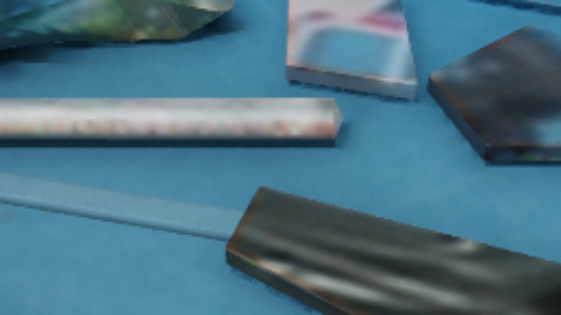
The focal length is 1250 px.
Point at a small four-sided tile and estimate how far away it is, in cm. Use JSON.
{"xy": [342, 27], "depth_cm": 16.8}
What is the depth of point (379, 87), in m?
0.16
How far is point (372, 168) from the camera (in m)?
0.16
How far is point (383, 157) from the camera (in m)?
0.16
